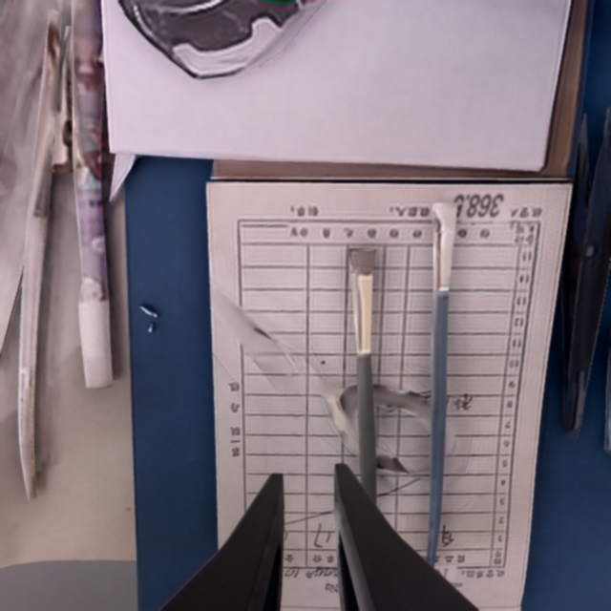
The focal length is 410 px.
(1) Depth estimate for the clear stick at [36, 221], please.
A: 0.682 m
B: 0.241 m
C: 0.405 m
D: 0.143 m
Solution: D
(2) Depth estimate for the spot at pixel [441, 38], please.
A: 0.070 m
B: 0.130 m
Solution: B
(3) Depth estimate for the blue paint brush at [441, 283], please.
A: 0.139 m
B: 0.039 m
C: 0.074 m
D: 0.261 m
Solution: A
(4) Depth estimate for the white paper sheet at [125, 166], please.
A: 0.090 m
B: 0.222 m
C: 0.142 m
Solution: C
(5) Depth estimate for the purple patterned pen at [91, 213], please.
A: 0.291 m
B: 0.596 m
C: 0.143 m
Solution: C
(6) Depth estimate for the spot at pixel [365, 235], please.
A: 0.265 m
B: 0.502 m
C: 0.140 m
Solution: C
(7) Estimate the distance from the camera to the spot at pixel [248, 543].
A: 0.070 m
B: 0.108 m
Solution: A
